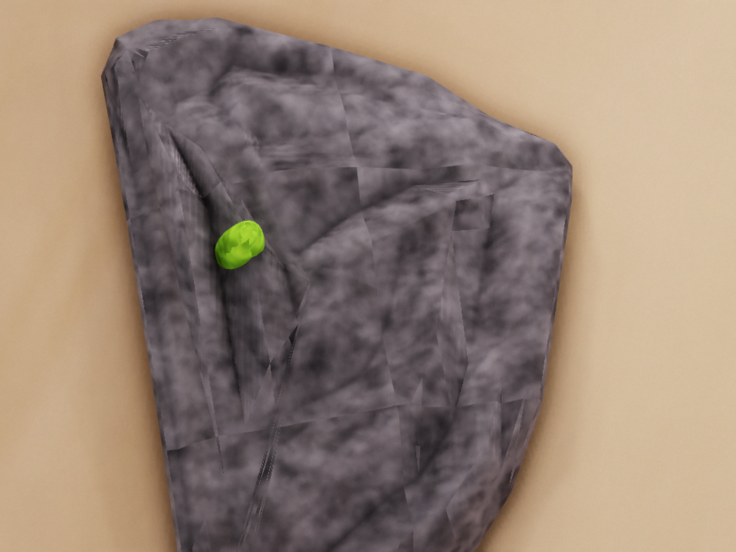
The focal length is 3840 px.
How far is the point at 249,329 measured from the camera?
1.910 ft

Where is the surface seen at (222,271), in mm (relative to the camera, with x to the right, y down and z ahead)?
(-22, -1, 589)

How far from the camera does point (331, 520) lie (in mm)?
577

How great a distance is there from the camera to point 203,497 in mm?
580

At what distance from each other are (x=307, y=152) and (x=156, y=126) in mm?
24

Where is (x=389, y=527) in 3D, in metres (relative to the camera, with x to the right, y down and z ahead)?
(0.003, 0.038, 0.578)

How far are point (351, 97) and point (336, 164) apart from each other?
1.5 centimetres

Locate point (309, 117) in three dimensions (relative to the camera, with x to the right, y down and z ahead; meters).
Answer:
(-0.009, -0.025, 0.599)

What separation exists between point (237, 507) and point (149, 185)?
2.14 inches

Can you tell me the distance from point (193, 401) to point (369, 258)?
0.034m

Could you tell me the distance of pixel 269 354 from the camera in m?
0.578

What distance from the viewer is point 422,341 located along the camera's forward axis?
1.912 ft

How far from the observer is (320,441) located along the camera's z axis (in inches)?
22.71

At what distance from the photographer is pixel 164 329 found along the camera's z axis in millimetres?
589

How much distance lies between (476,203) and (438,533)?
0.173 feet

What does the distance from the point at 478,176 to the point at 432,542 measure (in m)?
0.059

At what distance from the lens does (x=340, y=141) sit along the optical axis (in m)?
0.596

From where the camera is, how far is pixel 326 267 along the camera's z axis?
584mm
